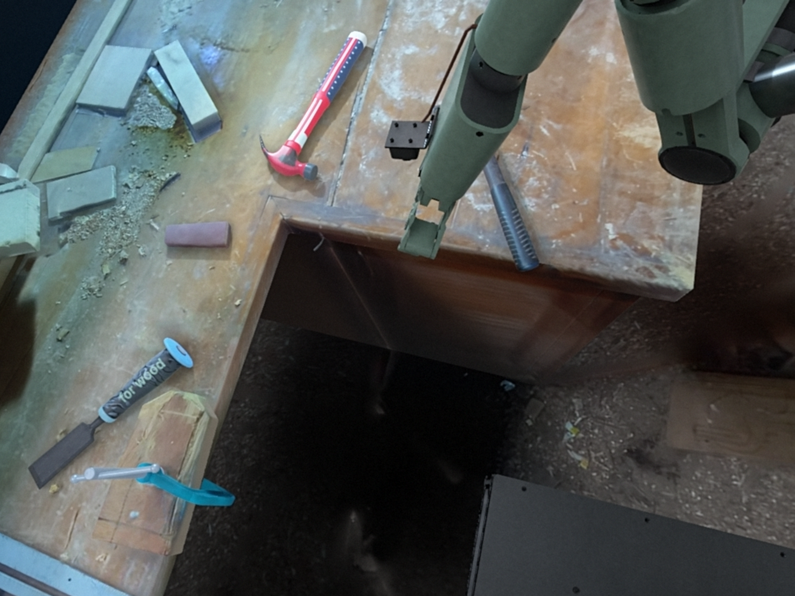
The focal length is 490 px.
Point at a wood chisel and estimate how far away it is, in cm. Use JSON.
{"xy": [39, 470], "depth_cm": 66.0}
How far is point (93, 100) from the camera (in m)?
0.85
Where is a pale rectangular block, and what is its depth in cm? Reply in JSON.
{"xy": [198, 96], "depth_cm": 81.3}
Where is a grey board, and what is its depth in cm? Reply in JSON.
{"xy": [87, 196], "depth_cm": 79.1}
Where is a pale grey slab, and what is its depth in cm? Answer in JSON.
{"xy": [124, 80], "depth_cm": 85.5}
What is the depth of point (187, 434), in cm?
61.7
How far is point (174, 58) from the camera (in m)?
0.85
